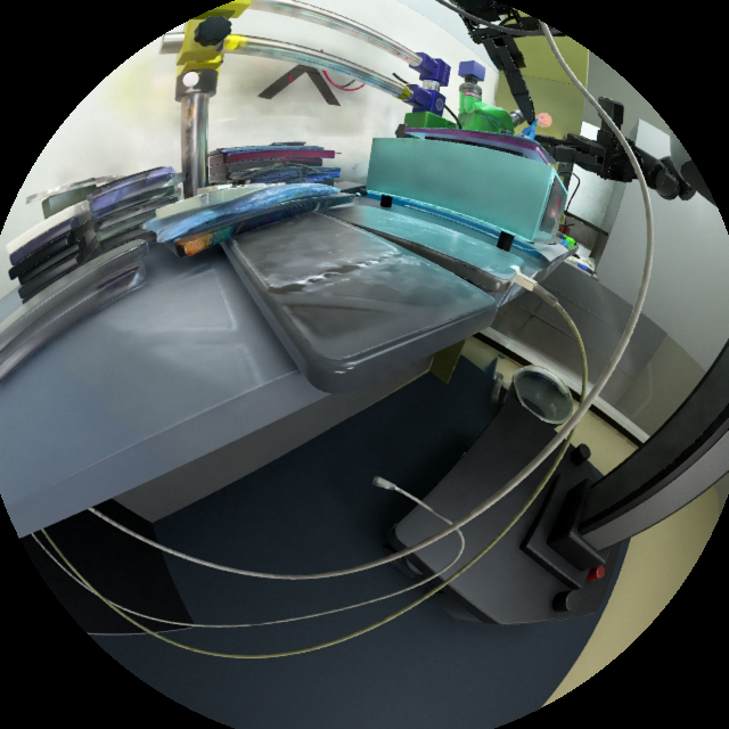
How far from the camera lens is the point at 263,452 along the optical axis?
2.519 feet

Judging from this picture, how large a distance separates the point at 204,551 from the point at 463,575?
707 millimetres

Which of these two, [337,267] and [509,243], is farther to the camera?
[509,243]

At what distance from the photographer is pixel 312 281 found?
0.087 meters

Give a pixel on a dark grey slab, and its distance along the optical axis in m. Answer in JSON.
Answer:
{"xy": [374, 284], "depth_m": 0.090}

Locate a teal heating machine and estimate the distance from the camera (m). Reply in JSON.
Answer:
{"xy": [518, 204], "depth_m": 0.169}

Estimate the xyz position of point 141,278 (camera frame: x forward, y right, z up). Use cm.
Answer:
(10.4, -12.1, 4.7)

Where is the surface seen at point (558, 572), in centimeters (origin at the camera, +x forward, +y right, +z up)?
(34.3, 42.5, -45.5)

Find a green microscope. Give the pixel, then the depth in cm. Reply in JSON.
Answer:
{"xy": [431, 101], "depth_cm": 28.1}

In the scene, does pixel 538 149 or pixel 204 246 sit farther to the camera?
pixel 538 149

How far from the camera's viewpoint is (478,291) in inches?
3.86

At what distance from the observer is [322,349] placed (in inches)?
2.43

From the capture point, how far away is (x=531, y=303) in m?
1.141

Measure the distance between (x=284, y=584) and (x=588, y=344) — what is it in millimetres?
1589

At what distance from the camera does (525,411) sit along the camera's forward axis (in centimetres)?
72.5

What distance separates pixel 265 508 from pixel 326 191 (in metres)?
0.827

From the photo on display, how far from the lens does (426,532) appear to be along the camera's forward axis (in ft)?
1.502

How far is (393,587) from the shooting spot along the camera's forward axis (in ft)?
1.849

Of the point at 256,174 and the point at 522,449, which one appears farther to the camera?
the point at 522,449

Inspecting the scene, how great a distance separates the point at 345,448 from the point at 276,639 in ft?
2.237
